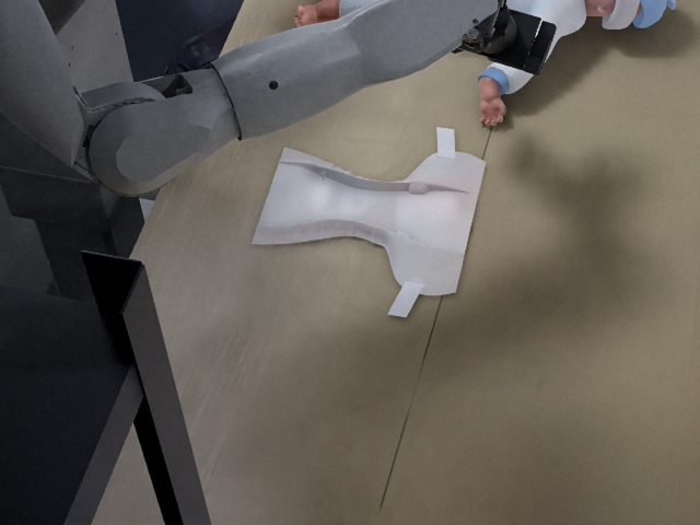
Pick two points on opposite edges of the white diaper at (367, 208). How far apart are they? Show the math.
Real span ≈ 27.4 cm
Edge pixels: (271, 186), (469, 233)
Span in the image = √((469 − 271)² + (233 − 186)²) = 204 px
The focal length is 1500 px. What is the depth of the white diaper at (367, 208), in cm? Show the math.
Distance = focal length × real span ÷ span in the image = 1500 × 27.4 ÷ 204 = 201.5 cm
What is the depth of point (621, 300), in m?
1.868
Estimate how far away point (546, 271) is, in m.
1.900
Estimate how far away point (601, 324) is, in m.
1.847
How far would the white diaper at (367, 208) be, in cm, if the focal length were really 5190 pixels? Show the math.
Distance = focal length × real span ÷ span in the image = 5190 × 27.4 ÷ 204 = 697.1 cm
